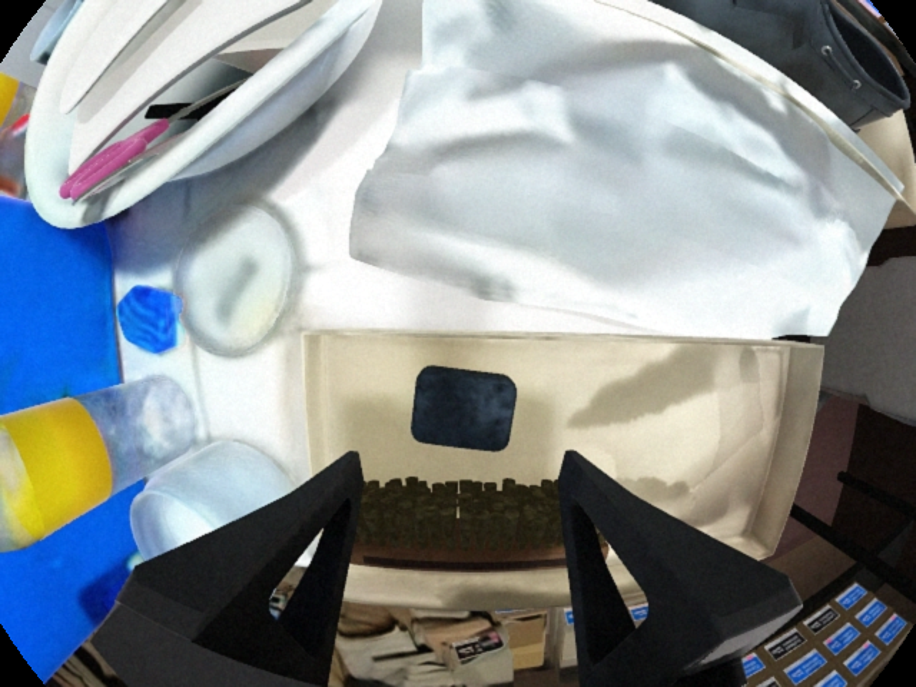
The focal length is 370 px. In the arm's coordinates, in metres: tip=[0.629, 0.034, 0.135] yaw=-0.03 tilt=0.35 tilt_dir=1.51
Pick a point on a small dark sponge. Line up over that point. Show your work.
Small dark sponge: at (451, 397)
Where the gripper would land: (460, 412)
Error right in the image ≈ -0.004 m
Error up in the image ≈ 0.007 m
Image right, in the arm's axes = (cos(yaw), sin(yaw)) = (cos(-0.03), sin(-0.03)) = (1.000, -0.030)
Image up, in the arm's axes = (-sin(yaw), cos(yaw)) = (0.030, 1.000)
Move = error right * image right + error up * image up = -0.004 * (1.000, -0.030) + 0.007 * (0.030, 1.000) = (-0.004, 0.007) m
Target = tip + move = (0.629, 0.034) + (-0.004, 0.007) = (0.625, 0.041) m
Distance to move = sqrt((-0.004)^2 + 0.007^2) = 0.008 m
Lined up to begin with (within 0.02 m)? 0.008 < 0.02, so yes
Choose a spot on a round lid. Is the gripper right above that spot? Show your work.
Round lid: at (228, 274)
Where the gripper would land: (460, 412)
Error right in the image ≈ -0.144 m
Error up in the image ≈ 0.068 m
Image right, in the arm's axes = (cos(yaw), sin(yaw)) = (cos(-0.03), sin(-0.03)) = (1.000, -0.030)
Image up, in the arm's axes = (-sin(yaw), cos(yaw)) = (0.030, 1.000)
Move = error right * image right + error up * image up = -0.144 * (1.000, -0.030) + 0.068 * (0.030, 1.000) = (-0.142, 0.072) m
Target = tip + move = (0.629, 0.034) + (-0.142, 0.072) = (0.487, 0.106) m
Distance to move = sqrt((-0.142)^2 + 0.072^2) = 0.159 m
Lined up (within 0.02 m)? 0.159 >= 0.02, so no
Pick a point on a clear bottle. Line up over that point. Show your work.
Clear bottle: at (155, 414)
Where the gripper would land: (460, 412)
Error right in the image ≈ -0.178 m
Error up in the image ≈ -0.013 m
Image right, in the arm's axes = (cos(yaw), sin(yaw)) = (cos(-0.03), sin(-0.03)) = (1.000, -0.030)
Image up, in the arm's axes = (-sin(yaw), cos(yaw)) = (0.030, 1.000)
Move = error right * image right + error up * image up = -0.178 * (1.000, -0.030) + (-0.013) * (0.030, 1.000) = (-0.178, -0.008) m
Target = tip + move = (0.629, 0.034) + (-0.178, -0.008) = (0.451, 0.026) m
Distance to move = sqrt((-0.178)^2 + (-0.008)^2) = 0.178 m
Lined up to begin with (within 0.02 m)? 0.178 >= 0.02, so no
